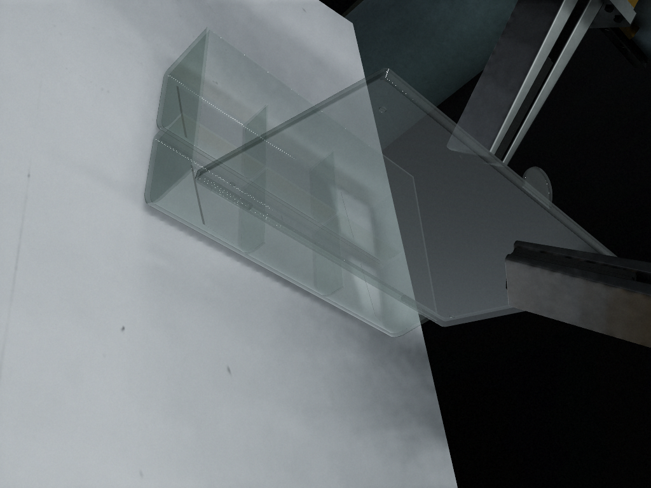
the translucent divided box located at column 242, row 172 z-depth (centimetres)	33.1
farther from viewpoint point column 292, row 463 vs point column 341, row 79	point column 341, row 79
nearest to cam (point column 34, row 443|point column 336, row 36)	point column 34, row 443
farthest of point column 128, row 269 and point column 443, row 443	point column 443, row 443
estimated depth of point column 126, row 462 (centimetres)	29.9
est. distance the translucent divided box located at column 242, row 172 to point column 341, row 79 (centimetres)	32.3
